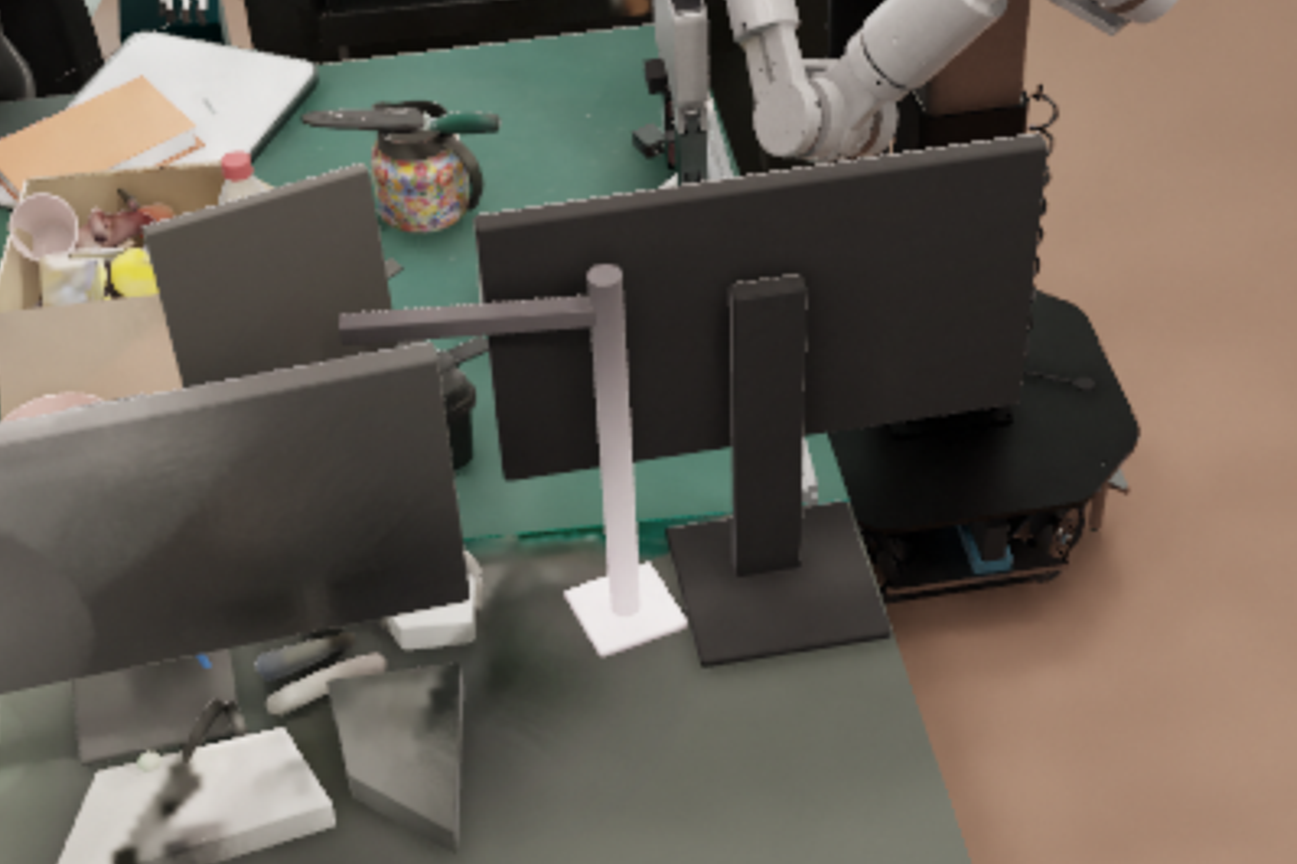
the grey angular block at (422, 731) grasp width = 0.11 m
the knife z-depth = 2.78 m
